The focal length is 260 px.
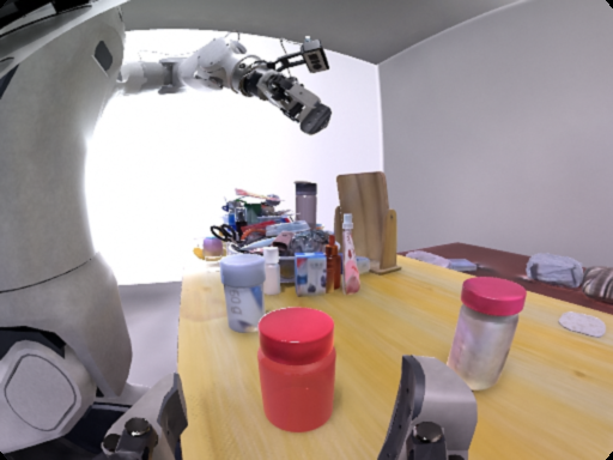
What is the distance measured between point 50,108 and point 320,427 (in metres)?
0.385

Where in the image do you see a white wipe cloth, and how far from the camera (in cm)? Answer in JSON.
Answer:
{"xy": [575, 319], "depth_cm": 23.1}

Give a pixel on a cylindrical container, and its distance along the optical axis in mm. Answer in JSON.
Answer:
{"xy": [247, 300], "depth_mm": 308}

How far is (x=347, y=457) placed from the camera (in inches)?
5.18

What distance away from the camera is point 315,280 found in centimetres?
44.3

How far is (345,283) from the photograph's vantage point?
0.444 meters

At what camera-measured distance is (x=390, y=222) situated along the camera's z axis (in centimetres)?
56.3

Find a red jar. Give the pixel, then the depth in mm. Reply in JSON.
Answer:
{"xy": [313, 386], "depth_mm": 152}

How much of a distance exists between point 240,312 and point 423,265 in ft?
1.638

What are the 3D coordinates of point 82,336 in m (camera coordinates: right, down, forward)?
(-0.250, 0.118, 0.196)

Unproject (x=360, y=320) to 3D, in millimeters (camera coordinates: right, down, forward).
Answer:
(78, 129, 351)

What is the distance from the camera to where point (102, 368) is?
219 millimetres

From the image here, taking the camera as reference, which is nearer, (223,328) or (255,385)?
(255,385)

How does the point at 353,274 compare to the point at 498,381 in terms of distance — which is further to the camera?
the point at 353,274

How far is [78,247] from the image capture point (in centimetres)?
22.5

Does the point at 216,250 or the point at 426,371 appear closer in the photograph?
the point at 426,371

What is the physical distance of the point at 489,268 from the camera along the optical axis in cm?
126.2

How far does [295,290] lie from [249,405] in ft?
0.965

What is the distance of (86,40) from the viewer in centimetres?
15.1

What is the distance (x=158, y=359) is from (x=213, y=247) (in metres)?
1.012
